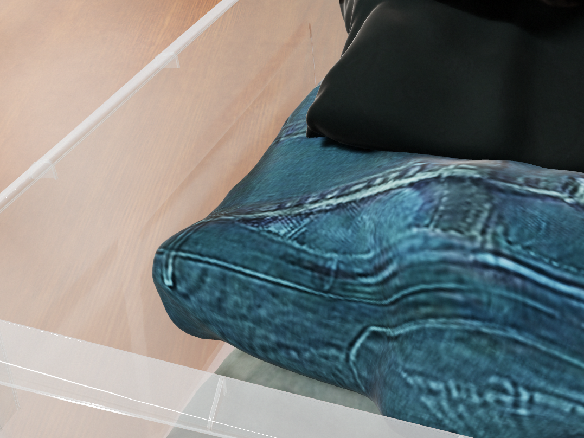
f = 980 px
the point at (323, 343) range from camera ... 305mm
farther target (the point at (265, 325), the point at (35, 135)) ... the point at (35, 135)
farther item, the point at (43, 129) vs the point at (498, 112) ... the point at (43, 129)
distance between the point at (265, 325) and the point at (447, 377) ... 66mm
